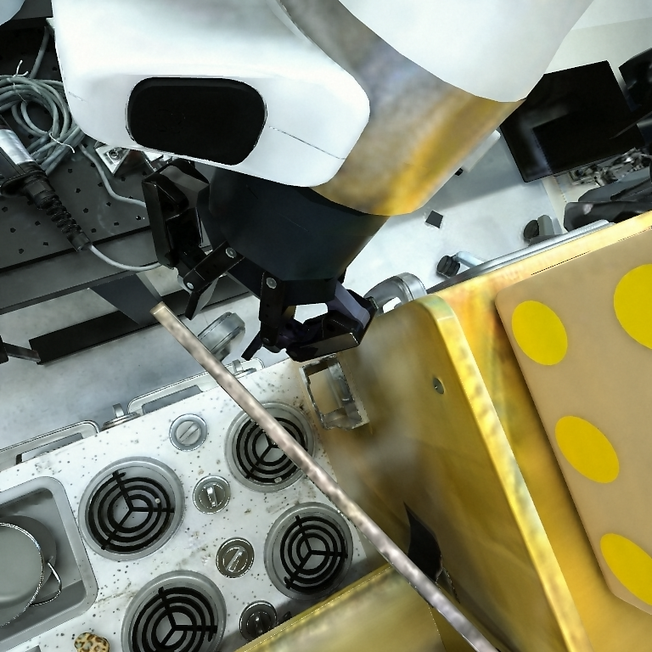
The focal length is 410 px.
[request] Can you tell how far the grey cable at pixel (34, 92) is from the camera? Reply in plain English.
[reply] Looks like 0.448 m.
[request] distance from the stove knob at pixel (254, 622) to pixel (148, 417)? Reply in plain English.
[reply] I get 0.323 m.
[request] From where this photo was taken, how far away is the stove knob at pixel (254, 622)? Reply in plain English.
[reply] Roughly 0.571 m from the viewpoint.
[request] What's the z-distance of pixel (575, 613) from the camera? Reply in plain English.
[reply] 0.200 m.
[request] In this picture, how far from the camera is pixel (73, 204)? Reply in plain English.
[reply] Looks like 0.465 m.
